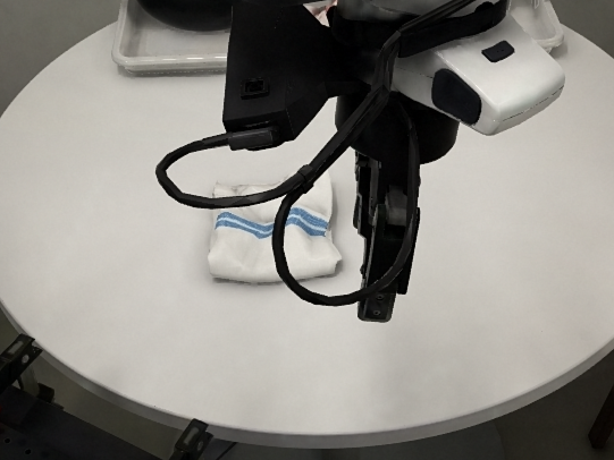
Operator: farther from camera: the spot at (x=548, y=359) or the spot at (x=62, y=399)?
Robot: the spot at (x=62, y=399)
Operator: Is the spot at (x=439, y=139) or the spot at (x=118, y=186) the nearer one?
Robot: the spot at (x=439, y=139)
Operator: Camera distance of the spot at (x=522, y=435)? [feet]
Robot: 6.2 ft
Operator: Less than 8 ft from the camera: is that where the spot at (x=590, y=188) is?
Robot: yes
